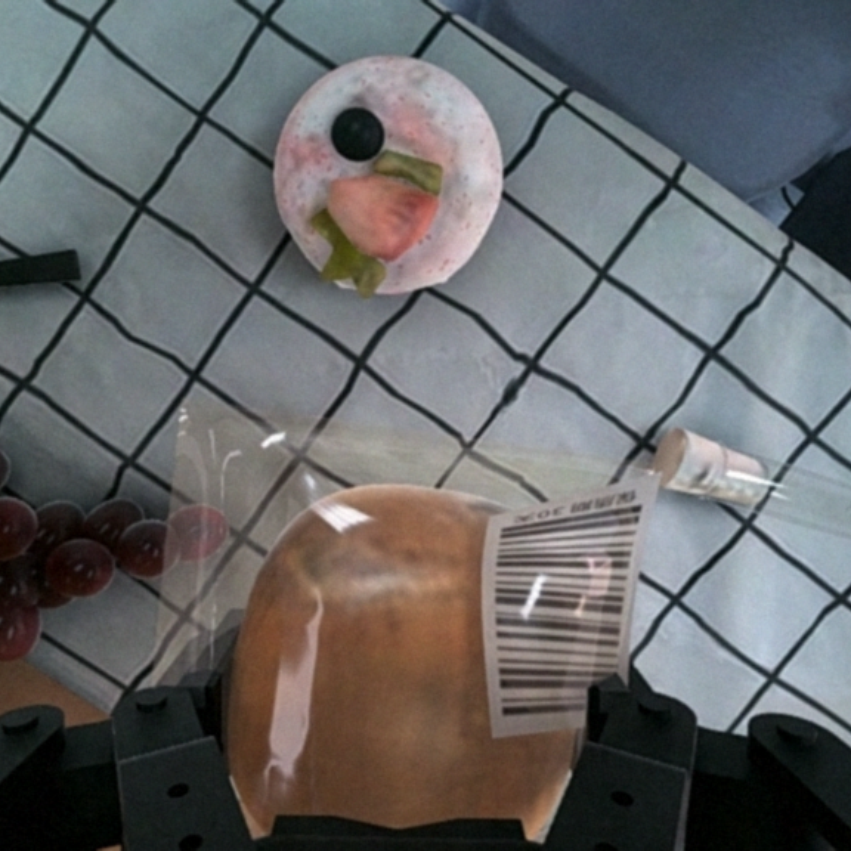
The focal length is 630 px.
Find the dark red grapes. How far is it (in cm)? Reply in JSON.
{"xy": [45, 573], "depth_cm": 20.9}
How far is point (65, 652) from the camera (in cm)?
23.7
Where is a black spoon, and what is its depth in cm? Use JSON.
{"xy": [55, 271], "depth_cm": 22.0}
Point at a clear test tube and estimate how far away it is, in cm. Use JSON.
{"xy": [748, 470], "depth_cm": 20.6}
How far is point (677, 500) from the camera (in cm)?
22.6
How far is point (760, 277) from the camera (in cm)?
21.7
